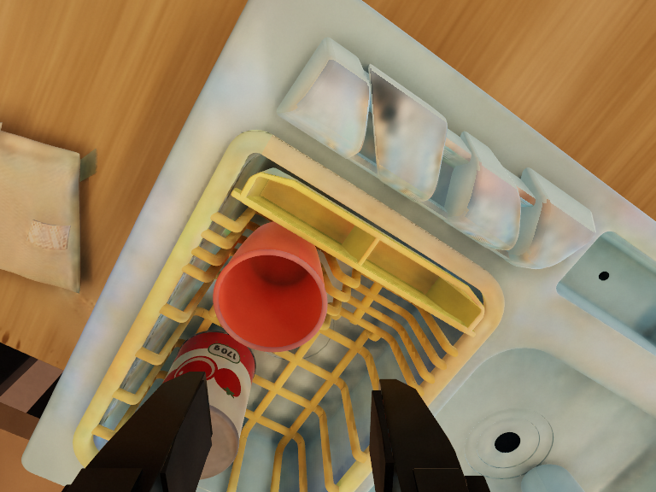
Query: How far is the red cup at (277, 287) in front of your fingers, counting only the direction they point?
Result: That'd be 3.2 in.
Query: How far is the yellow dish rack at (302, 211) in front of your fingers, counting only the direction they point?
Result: That'd be 3.4 in.
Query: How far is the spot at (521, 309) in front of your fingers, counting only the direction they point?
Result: That'd be 2.2 in.
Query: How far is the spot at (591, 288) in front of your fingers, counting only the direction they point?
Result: That'd be 3.7 in.
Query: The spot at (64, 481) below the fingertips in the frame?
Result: Yes.
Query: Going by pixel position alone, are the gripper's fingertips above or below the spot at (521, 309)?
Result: In the photo, the gripper's fingertips are below the spot at (521, 309).
